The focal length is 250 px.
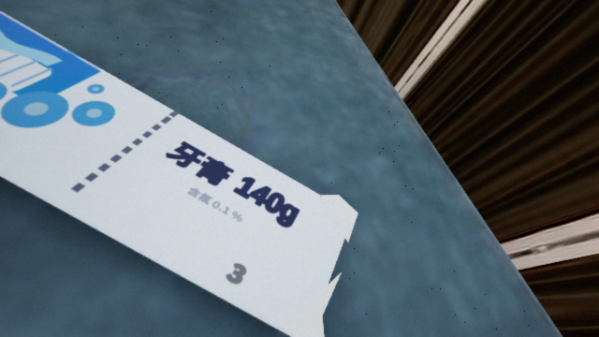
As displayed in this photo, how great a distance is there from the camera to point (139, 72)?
0.164 meters

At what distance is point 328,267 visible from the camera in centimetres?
9.5

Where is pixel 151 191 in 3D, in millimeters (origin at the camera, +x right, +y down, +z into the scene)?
(-53, 8, 91)

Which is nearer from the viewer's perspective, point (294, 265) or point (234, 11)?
point (294, 265)

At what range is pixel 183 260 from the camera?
8.2 cm

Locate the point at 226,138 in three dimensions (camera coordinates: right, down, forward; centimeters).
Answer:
(-4.5, -1.9, 15.6)

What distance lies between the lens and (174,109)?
156mm

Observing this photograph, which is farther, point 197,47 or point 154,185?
point 197,47

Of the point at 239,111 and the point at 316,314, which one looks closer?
the point at 316,314

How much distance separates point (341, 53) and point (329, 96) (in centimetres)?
6.9

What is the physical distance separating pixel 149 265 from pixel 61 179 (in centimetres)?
4.8

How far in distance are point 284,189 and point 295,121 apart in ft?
0.280

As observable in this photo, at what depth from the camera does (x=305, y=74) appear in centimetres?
21.4

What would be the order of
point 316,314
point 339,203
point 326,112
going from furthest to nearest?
point 326,112 → point 339,203 → point 316,314

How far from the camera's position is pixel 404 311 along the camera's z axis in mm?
131

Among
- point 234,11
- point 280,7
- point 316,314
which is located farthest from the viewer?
point 280,7

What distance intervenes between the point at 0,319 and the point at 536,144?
731mm

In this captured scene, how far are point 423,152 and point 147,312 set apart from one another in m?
0.203

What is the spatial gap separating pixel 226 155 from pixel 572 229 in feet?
2.105

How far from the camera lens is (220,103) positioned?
0.169 meters

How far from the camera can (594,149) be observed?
0.437 meters

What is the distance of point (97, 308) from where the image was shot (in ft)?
0.318

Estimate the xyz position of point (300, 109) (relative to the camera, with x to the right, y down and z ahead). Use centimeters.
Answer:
(0.1, -4.4, 18.9)
